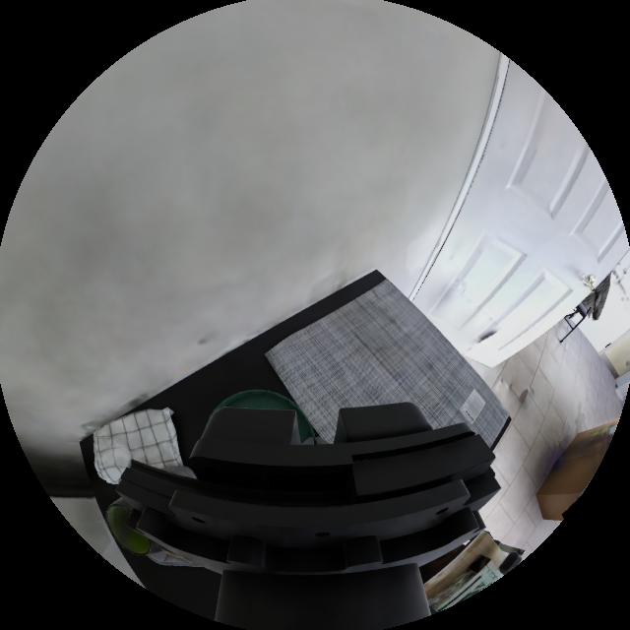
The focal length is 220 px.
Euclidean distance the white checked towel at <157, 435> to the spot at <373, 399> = 0.405m
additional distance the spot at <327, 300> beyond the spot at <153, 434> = 0.187m
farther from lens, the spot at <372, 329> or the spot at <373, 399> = the spot at <372, 329>
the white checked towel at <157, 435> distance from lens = 0.291m
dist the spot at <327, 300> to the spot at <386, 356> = 0.172m
